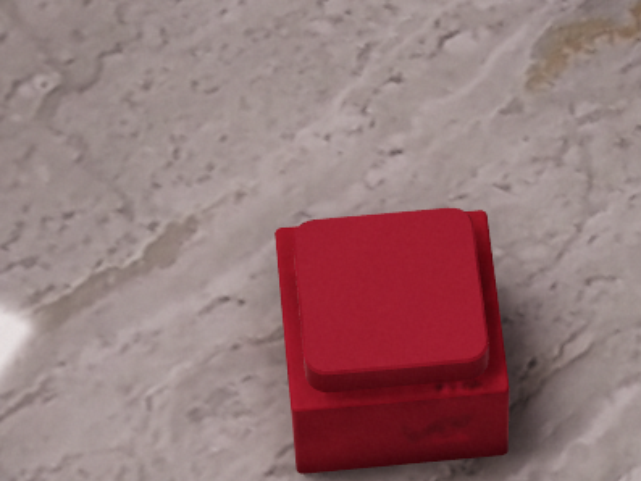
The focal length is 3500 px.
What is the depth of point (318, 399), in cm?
50.4
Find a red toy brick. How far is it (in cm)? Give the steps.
Pixel: (357, 373)
Opposite edges: (382, 213), (406, 464)
Size in pixels = sqrt((406 - 382)^2 + (464 - 213)^2) = 252 px
Physical size ≈ 3.8 cm
Depth = focal length * physical size / size in pixels = 3500 * 3.8 / 252 = 52.8 cm
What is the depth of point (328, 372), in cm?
50.0
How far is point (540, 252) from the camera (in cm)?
54.1
